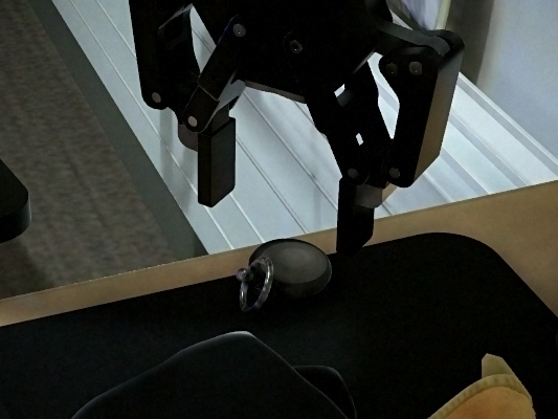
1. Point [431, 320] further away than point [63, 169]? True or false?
False
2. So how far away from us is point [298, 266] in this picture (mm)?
566mm
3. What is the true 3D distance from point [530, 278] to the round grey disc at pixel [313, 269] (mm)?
102mm
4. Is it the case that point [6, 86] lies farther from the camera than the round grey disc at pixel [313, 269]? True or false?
True
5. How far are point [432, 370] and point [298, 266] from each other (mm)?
80mm
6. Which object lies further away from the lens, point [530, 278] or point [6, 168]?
Point [6, 168]
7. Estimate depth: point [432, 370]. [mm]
524mm
